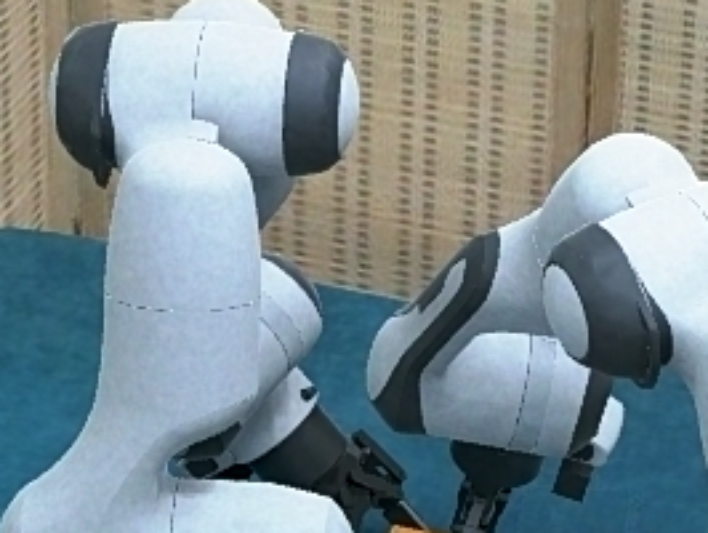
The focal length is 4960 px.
What distance is the point at <443, 254> from the camera at? Give it in m. No need to be exact. Just the number.
4.7
What distance is the point at <485, 38> from the camera at? Give it in m. No need to be exact. Just the number.
4.6
What distance is the point at <477, 51> from the camera at? Give it in m. No need to be exact. Just the number.
4.6
What distance is the point at <259, 86> from the camera at? Give it in m. No need to be exact. Just the number.
3.5
What distance is the point at <475, 411> from the camera at? Give it in m. No need to be exact. Just the number.
3.7
What distance is the point at <280, 158> from the camera at? Give it in m. No need to be exact. Just the number.
3.5
How much distance separates the camera from the point at <389, 35>? Give it in m. No need to be exact. Just the number.
4.6
